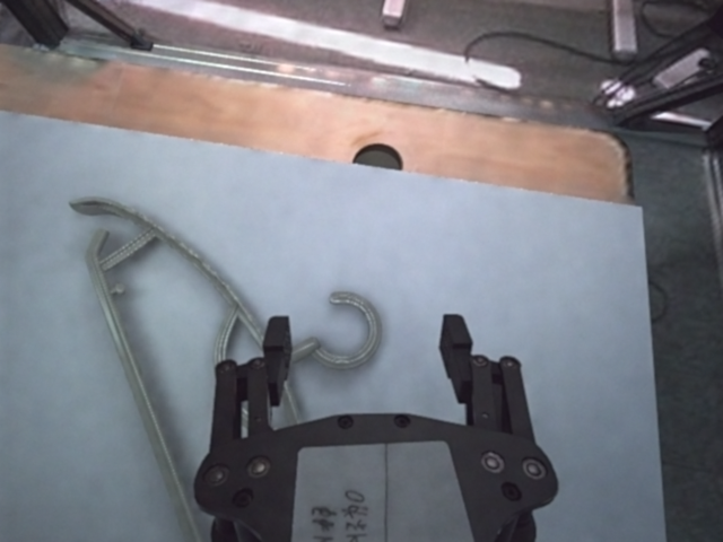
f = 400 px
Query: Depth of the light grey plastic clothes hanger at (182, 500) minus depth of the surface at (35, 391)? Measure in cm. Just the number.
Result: -4.2
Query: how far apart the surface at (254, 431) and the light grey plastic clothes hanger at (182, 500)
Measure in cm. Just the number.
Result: 20.6
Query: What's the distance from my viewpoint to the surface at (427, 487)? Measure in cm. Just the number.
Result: 9.8
